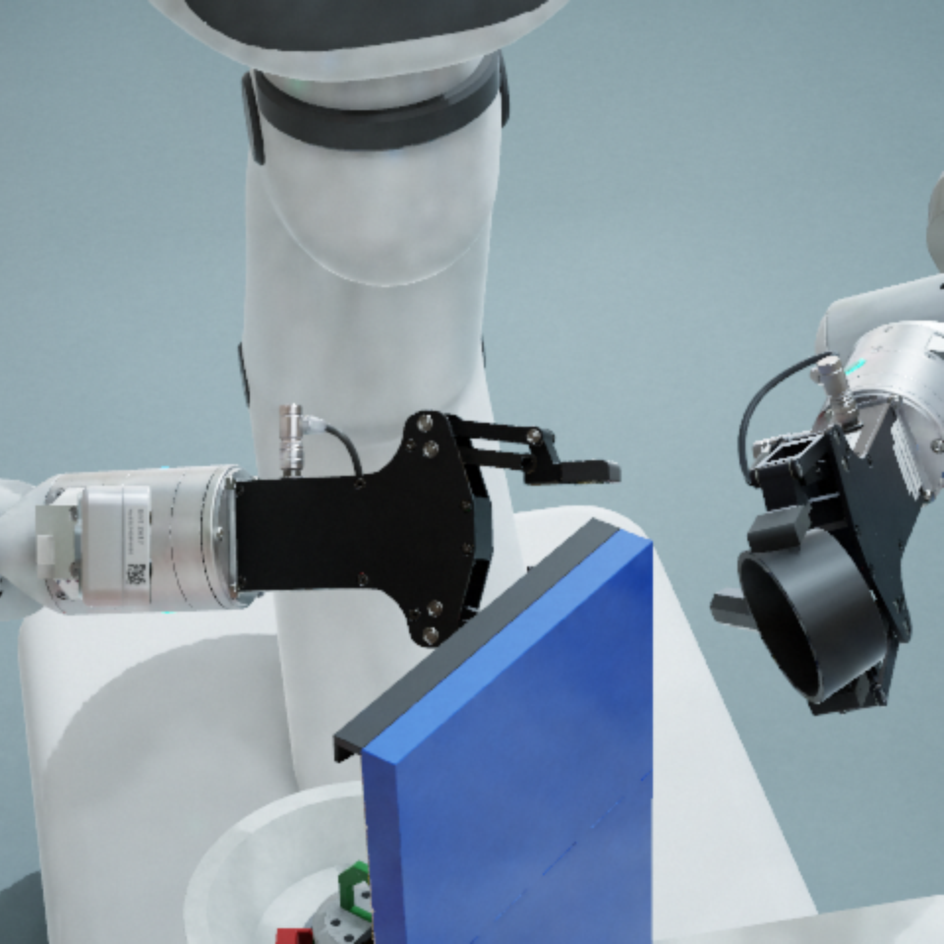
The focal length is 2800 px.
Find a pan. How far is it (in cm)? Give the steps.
Position in the image: (805, 624)
Edges: (743, 551), (873, 665)
Size in the image = √((873 − 743)² + (665 − 551)²) = 173 px
True size ≈ 6.0 cm
Distance = focal length × true size ÷ size in the image = 2800 × 6.0 ÷ 173 = 97.1 cm
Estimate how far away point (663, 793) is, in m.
1.820
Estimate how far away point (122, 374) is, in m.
2.825
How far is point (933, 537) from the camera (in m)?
2.502
